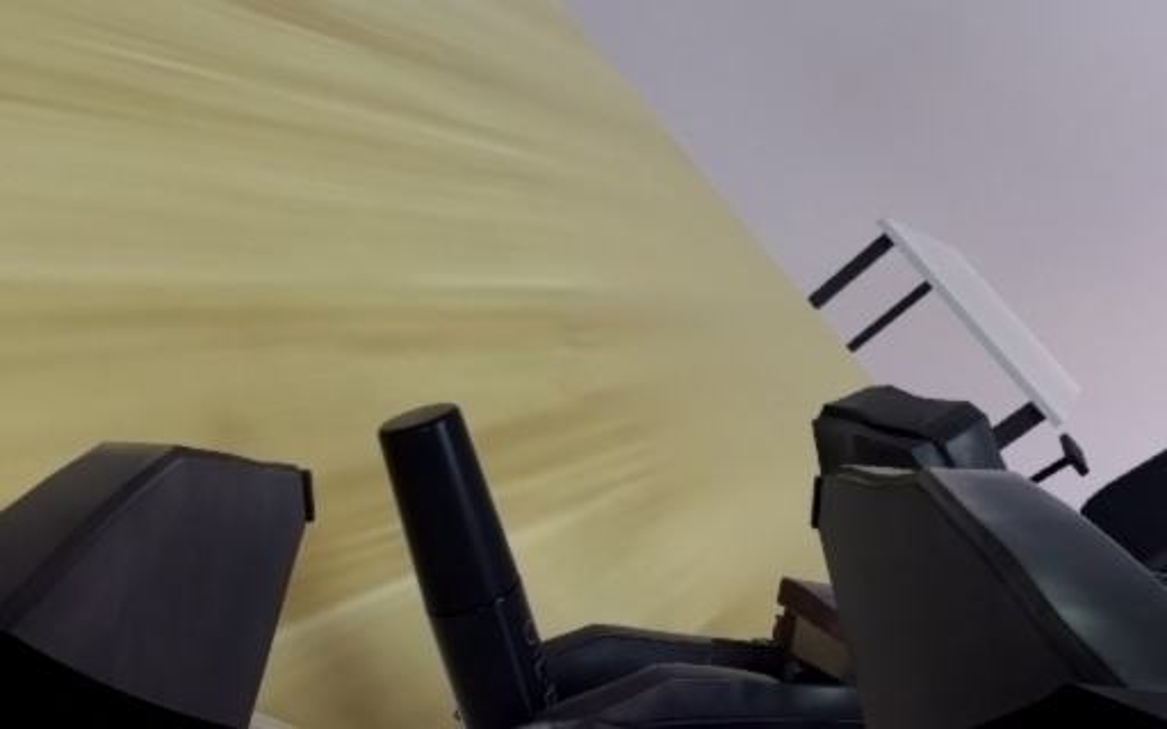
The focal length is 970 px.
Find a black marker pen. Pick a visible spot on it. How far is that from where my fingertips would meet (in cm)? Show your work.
Where the fingertips would meet: pixel (562, 497), depth ~ 9.3 cm
Black marker pen: pixel (498, 675), depth ~ 15.5 cm
Forward = object depth - fingertip depth = 15.5 - 9.3 = 6.2 cm
Right of the fingertips ~ -1.2 cm
Down from the fingertips ~ 3.7 cm
Distance = sqrt(forward**2 + right**2 + down**2) = sqrt(6.2**2 + (-1.2)**2 + 3.7**2) = 7.3 cm
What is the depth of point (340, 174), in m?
0.52
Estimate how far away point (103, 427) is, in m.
0.30
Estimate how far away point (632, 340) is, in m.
0.66
